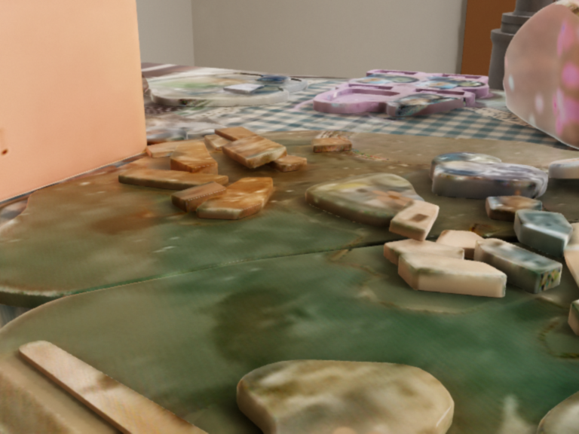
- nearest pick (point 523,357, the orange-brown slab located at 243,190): point 523,357
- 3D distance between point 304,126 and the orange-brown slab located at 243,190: 6 inches
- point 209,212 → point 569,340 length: 5 inches
